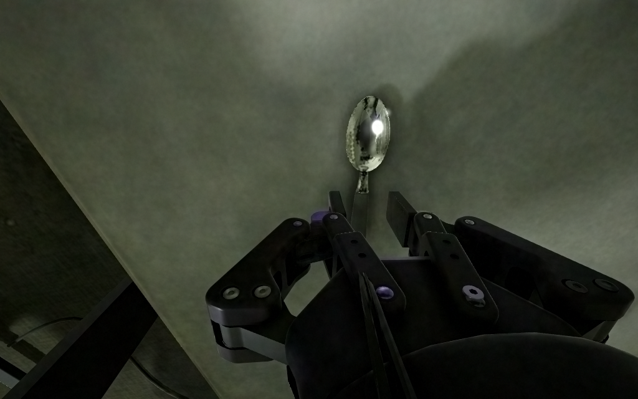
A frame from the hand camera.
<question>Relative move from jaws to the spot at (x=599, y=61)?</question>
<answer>Right 153 mm / up 89 mm / forward 24 mm.</answer>
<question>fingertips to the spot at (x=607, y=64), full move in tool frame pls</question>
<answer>Right 159 mm / up 87 mm / forward 24 mm.</answer>
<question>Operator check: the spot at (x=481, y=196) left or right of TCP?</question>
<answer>Right.</answer>
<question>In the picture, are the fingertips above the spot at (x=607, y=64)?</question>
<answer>No.</answer>
